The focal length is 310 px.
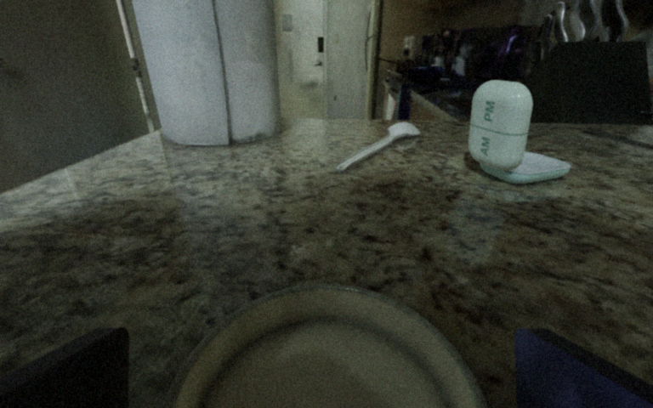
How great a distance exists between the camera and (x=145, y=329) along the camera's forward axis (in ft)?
0.36

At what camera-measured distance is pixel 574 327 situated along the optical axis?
111 mm

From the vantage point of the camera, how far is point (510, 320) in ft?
0.37

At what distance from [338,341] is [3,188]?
176.8 cm

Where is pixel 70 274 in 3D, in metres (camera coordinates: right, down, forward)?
(-0.112, 0.031, 0.136)

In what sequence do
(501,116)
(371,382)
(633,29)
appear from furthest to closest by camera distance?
(633,29), (501,116), (371,382)

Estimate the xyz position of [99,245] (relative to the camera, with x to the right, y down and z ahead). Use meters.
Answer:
(-0.115, 0.021, 0.156)

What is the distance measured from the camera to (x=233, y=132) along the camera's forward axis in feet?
1.04

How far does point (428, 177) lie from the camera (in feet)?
0.79

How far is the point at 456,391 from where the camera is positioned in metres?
0.08

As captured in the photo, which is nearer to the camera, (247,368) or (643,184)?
(247,368)

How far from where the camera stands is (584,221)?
0.18m

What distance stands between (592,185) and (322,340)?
0.790 ft

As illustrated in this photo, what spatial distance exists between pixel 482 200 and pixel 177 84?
28.2cm

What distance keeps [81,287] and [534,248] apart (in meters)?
0.21

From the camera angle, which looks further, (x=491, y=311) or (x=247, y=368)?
(x=491, y=311)

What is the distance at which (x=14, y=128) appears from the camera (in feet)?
4.26
